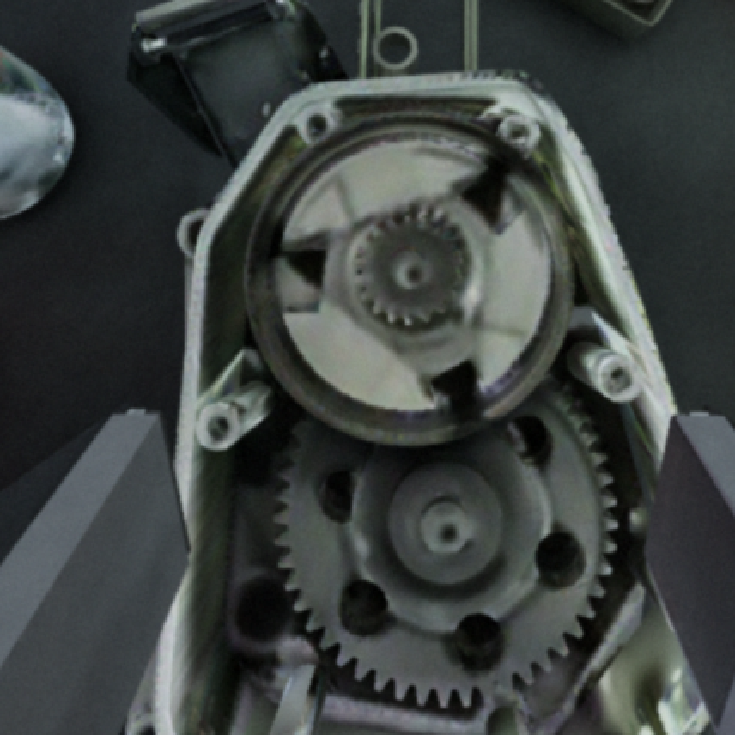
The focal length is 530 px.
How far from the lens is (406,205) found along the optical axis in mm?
132

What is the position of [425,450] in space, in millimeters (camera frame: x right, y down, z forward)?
(18, 15, 157)

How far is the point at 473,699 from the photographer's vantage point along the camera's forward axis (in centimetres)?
18.1

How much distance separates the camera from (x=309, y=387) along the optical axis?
0.146 meters

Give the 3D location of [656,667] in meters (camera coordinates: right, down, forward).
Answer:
(0.075, 0.066, 0.159)

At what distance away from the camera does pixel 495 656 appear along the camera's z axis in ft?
0.558

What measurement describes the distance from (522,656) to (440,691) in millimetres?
23

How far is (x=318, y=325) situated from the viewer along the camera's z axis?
140 millimetres

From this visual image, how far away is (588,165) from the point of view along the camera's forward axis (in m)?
0.121

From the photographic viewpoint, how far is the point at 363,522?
0.533 ft

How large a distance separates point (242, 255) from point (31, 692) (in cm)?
11.7

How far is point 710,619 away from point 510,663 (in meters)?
0.107

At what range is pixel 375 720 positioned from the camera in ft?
0.609

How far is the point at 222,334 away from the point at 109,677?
0.298 feet
